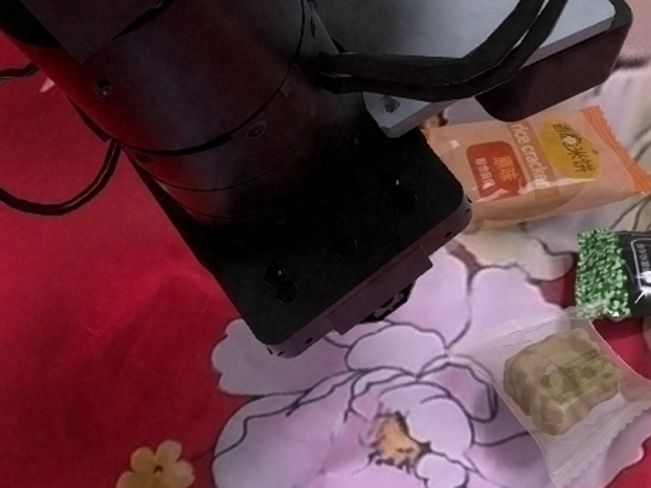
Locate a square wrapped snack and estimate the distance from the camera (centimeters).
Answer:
(566,416), 45.8 centimeters

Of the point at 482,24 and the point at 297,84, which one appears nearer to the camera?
the point at 297,84

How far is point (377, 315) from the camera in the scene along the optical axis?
1.413 feet

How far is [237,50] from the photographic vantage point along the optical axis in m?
0.269

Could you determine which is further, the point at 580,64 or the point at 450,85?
the point at 580,64

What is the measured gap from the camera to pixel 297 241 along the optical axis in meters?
0.338

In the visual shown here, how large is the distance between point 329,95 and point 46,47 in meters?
0.083

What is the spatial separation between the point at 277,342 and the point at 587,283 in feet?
0.710

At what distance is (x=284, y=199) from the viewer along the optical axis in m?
0.324

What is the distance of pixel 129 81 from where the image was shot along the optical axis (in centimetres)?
26.2

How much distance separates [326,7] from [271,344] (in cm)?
9.1

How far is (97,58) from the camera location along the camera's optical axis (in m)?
0.253

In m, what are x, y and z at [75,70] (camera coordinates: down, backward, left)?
(-0.034, -0.258, 0.049)

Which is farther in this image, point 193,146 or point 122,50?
point 193,146

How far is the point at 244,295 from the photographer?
13.27 inches

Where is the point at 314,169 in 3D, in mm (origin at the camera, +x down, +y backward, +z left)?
(-18, -321, 3)

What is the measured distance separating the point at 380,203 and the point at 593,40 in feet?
0.235

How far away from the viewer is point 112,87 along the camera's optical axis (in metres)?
0.264

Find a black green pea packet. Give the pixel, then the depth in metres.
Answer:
[643, 267], 0.504 metres
